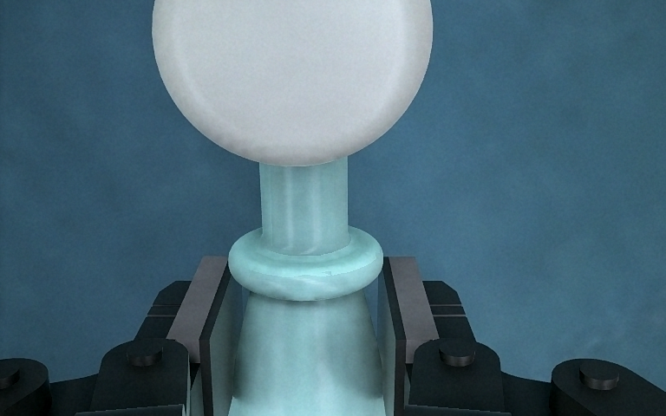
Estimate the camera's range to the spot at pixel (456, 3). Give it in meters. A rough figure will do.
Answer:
The camera is 0.22 m from the spot at pixel (456, 3).
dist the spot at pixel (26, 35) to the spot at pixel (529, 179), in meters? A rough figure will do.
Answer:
About 0.15 m.
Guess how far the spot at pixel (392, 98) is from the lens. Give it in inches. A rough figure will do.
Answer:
Close to 4 in.
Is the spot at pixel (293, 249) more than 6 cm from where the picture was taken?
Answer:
yes
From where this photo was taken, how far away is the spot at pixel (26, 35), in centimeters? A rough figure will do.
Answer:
Roughly 22 cm from the viewpoint.
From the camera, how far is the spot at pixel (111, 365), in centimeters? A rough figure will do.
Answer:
Somewhere near 11 cm.
